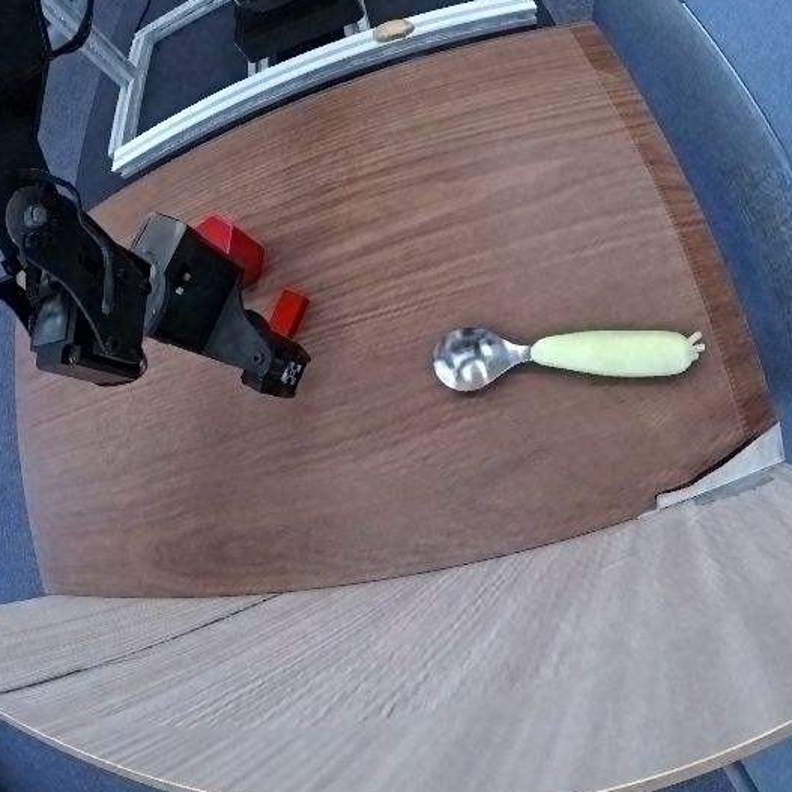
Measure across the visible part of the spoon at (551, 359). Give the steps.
Real size ≈ 14.3 cm
Opposite edges: (433, 359), (694, 359)
Size in pixels = 694 - 433 = 261 px
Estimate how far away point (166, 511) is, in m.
0.264
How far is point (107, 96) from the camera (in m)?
0.387
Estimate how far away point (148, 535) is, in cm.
26.3
